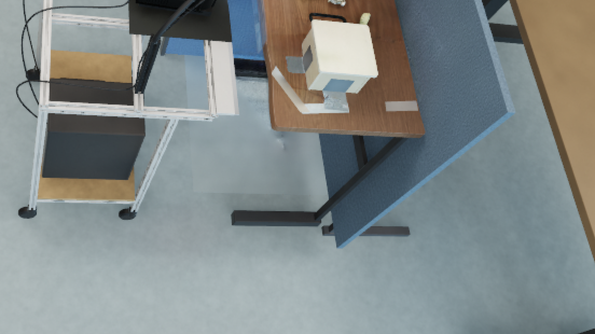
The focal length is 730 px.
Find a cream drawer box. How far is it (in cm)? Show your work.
Location: (338, 60)
Endpoints: (338, 79), (343, 22)
Size in pixels = √((343 − 338)² + (79 − 22)²) = 57 px
Physical size ≈ 14.8 cm
Depth = focal length × physical size / size in pixels = 730 × 14.8 / 57 = 189.5 cm
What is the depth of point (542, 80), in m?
2.017
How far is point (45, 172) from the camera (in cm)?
206.3
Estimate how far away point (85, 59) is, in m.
2.320
